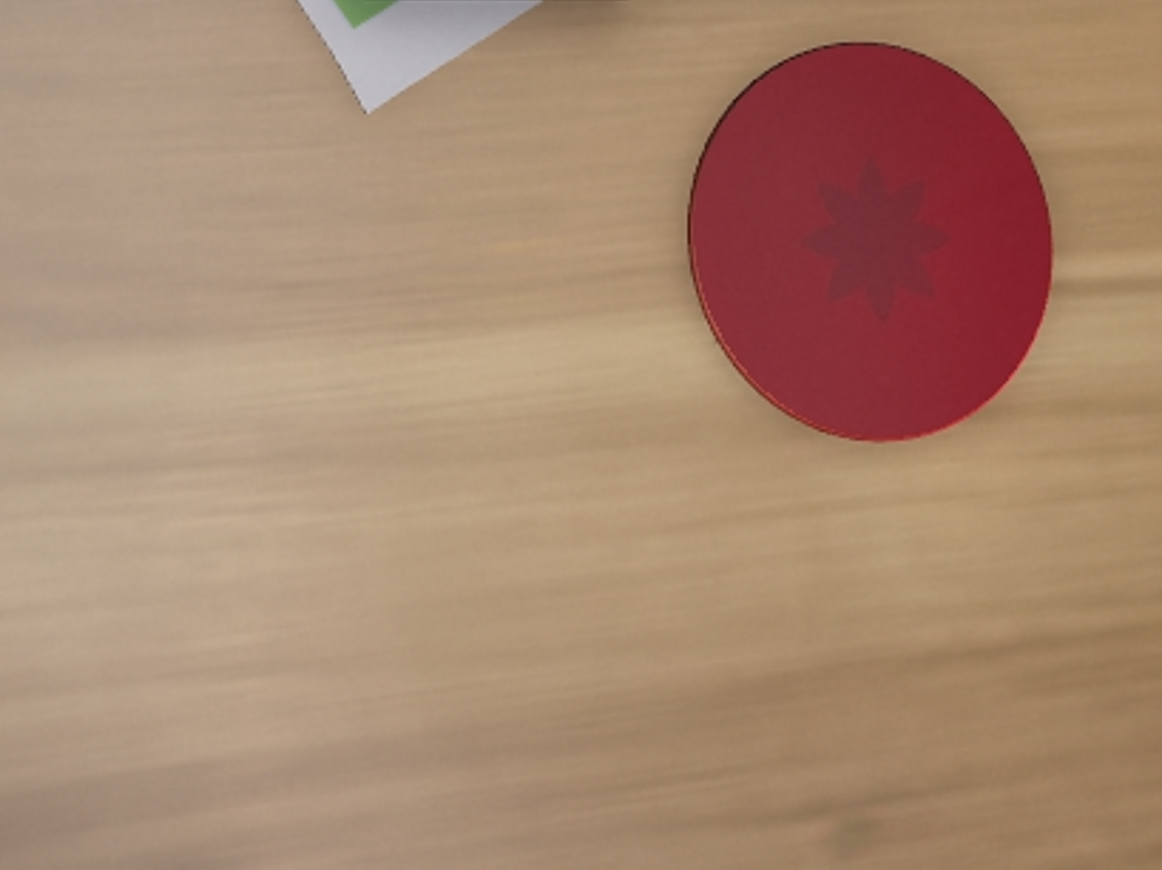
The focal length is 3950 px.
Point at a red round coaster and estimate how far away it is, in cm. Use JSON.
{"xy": [813, 260], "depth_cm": 88.2}
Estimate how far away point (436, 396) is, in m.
0.84
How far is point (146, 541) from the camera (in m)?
0.81
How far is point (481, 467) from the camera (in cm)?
84.5
